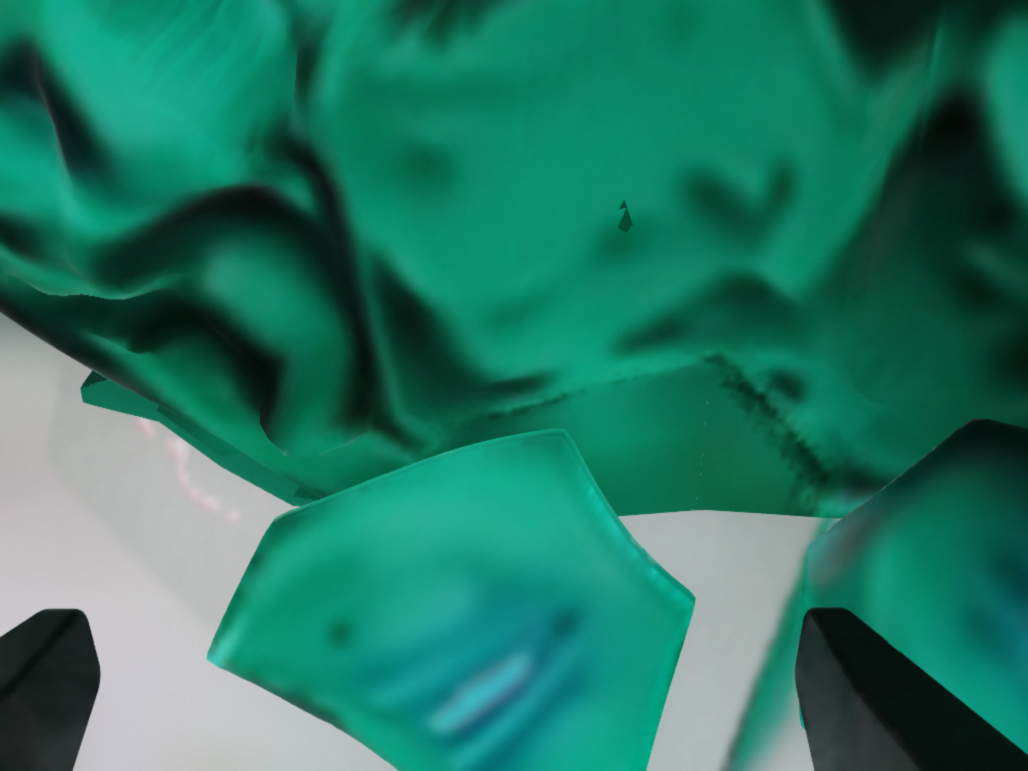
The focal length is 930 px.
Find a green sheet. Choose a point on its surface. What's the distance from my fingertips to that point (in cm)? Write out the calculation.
Where the fingertips would meet: at (447, 645), depth ≈ 10.2 cm
Green sheet: at (499, 636), depth ≈ 12.4 cm
Ahead = object depth - fingertip depth = 12.4 - 10.2 = 2.2 cm
Right of the fingertips ≈ 0.5 cm
Down from the fingertips ≈ 0.5 cm
Straight-line distance = √(ahead² + right² + down²) = √(2.2² + 0.5² + 0.5²) = 2.3 cm
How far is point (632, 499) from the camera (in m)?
0.147
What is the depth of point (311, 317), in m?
0.141
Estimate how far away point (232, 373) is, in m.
0.145
